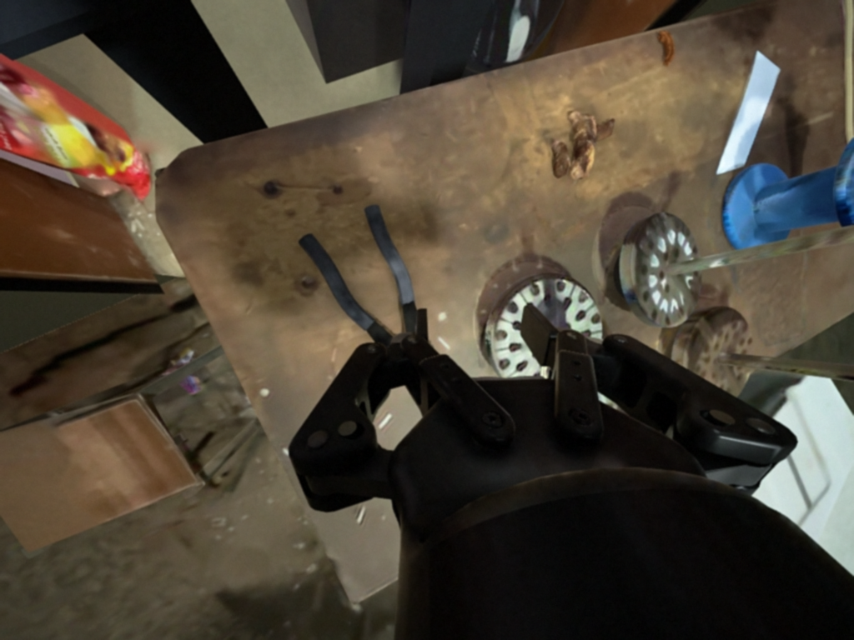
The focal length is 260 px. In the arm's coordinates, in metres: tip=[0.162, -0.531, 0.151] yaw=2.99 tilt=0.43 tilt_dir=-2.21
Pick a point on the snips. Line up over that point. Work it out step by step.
Snips: pixel (335, 277)
Going straight down, the gripper lands at: (428, 308)
Gap right in the image ≈ -0.101 m
Gap up in the image ≈ 0.036 m
Image right, in the arm's axes = (cos(yaw), sin(yaw)) = (cos(2.99), sin(2.99)) = (-0.989, 0.151)
Image up, in the arm's axes = (-sin(yaw), cos(yaw)) = (-0.151, -0.989)
Move = gap right × image right + gap up × image up = -0.101 × (-0.989, 0.151) + 0.036 × (-0.151, -0.989) = (0.094, -0.051) m
New position = tip + move = (0.162, -0.531) + (0.094, -0.051) = (0.256, -0.582) m
Distance to move = √(0.094² + (-0.051)²) = 0.107 m
Lined up before the move (within 0.02 m)? 0.107 ≥ 0.02, so no
